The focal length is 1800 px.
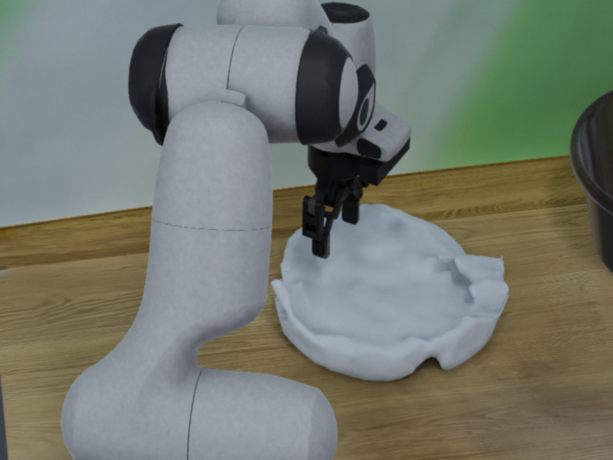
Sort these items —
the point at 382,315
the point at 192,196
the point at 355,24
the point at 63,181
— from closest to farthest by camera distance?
the point at 192,196 → the point at 355,24 → the point at 382,315 → the point at 63,181

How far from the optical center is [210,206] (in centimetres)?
159.2

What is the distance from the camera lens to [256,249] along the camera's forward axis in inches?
63.71

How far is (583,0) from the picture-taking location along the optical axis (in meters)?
2.458

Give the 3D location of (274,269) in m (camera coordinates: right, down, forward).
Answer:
(-0.042, 0.053, 2.407)

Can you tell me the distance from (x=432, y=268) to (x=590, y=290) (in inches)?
8.40

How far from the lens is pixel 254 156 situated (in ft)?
5.272

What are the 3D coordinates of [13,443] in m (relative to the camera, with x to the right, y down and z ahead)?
(-0.348, 0.254, 2.147)

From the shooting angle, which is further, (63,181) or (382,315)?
(63,181)

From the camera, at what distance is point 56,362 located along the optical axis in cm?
225.9

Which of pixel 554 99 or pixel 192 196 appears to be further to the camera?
pixel 554 99

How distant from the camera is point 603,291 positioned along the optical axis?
93.40 inches

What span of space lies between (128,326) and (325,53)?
75.7cm

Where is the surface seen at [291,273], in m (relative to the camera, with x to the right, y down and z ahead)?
(-0.019, 0.056, 2.329)

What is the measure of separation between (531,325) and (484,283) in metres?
0.089

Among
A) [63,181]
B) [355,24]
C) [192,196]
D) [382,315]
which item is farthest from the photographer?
[63,181]

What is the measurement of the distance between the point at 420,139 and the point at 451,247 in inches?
8.18

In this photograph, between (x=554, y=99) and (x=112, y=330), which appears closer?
(x=112, y=330)

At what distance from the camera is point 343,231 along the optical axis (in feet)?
7.838

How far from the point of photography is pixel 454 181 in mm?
2563

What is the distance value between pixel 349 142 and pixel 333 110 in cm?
43.2

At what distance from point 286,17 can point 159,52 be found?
0.450 feet

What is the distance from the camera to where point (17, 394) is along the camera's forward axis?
221.3cm
